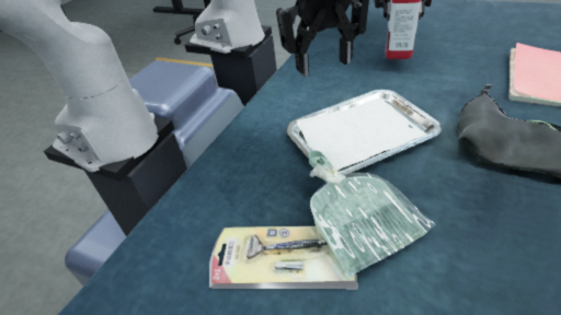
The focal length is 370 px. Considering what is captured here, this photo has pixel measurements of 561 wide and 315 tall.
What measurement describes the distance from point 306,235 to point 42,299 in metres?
1.315

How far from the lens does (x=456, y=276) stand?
0.484 metres

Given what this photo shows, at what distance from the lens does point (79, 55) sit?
584 millimetres

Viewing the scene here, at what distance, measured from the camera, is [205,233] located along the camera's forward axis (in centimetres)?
58.1

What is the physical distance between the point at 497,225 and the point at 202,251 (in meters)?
0.436

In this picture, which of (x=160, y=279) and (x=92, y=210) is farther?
(x=92, y=210)

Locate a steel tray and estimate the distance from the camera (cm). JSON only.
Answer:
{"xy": [416, 113], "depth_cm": 73.2}

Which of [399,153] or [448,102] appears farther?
[448,102]

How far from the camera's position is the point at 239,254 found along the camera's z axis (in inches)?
21.22

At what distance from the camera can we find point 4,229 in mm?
1671

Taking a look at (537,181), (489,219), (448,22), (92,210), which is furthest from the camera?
(92,210)

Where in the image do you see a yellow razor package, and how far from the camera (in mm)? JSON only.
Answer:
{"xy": [271, 263], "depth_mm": 523}

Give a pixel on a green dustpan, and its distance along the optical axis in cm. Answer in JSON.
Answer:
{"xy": [362, 205], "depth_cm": 54.5}

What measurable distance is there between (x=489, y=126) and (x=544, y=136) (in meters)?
0.084

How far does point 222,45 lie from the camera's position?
1.044 metres

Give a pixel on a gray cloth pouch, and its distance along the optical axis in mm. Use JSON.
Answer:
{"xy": [478, 116], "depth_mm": 663}

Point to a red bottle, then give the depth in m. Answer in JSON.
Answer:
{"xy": [402, 13], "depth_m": 0.791}

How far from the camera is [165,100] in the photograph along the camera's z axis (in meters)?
0.857

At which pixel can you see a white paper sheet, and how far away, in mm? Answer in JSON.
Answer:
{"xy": [348, 146], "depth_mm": 695}

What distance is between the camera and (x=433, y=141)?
0.685m

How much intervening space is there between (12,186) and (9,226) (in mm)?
303

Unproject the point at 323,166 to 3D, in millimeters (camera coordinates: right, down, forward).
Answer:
(69, 15, 585)

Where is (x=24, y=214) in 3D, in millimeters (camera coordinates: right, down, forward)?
(-1197, 269, 1726)
